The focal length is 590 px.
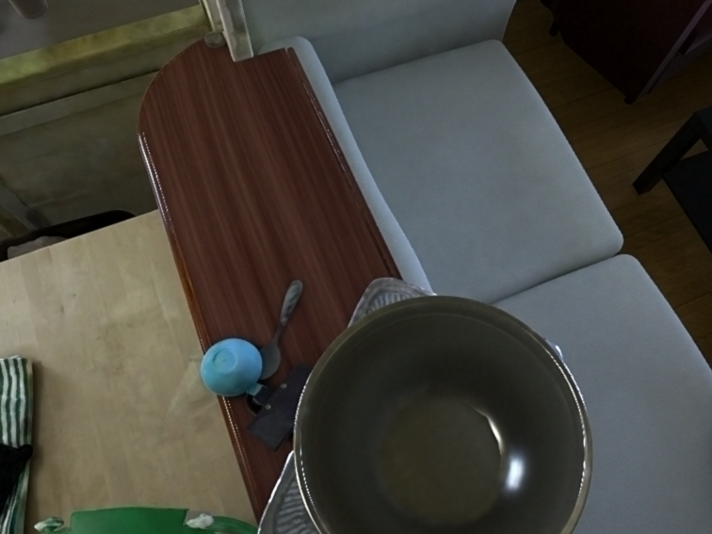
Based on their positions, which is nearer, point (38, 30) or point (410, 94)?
point (38, 30)

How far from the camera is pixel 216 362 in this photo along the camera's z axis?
0.74m

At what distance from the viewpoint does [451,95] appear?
168.2 centimetres

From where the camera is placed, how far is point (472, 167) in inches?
62.84

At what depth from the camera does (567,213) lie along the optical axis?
5.081 feet

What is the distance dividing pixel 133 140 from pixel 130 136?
20mm

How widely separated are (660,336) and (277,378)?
3.493 ft

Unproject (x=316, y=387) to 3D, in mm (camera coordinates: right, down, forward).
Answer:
(-36, 112, 559)

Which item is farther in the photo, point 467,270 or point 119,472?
point 467,270

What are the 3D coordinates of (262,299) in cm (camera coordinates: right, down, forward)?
(-12.4, 4.3, 80.1)

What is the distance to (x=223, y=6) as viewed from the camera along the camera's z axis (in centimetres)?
83.7

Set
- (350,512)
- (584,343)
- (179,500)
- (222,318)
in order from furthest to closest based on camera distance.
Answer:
(584,343)
(179,500)
(222,318)
(350,512)

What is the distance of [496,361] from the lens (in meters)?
0.62

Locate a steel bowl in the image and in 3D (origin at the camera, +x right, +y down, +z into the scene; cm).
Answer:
(443,500), at (9.0, 24.0, 61.6)

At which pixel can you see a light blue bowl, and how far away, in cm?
(225,361), 73.6 cm

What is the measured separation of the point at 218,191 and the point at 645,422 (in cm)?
109.7

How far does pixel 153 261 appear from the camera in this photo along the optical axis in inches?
39.07

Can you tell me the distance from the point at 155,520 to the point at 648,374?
46.06 inches

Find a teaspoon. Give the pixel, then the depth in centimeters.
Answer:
(293, 295), 80.0 centimeters

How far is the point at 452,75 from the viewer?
5.614ft
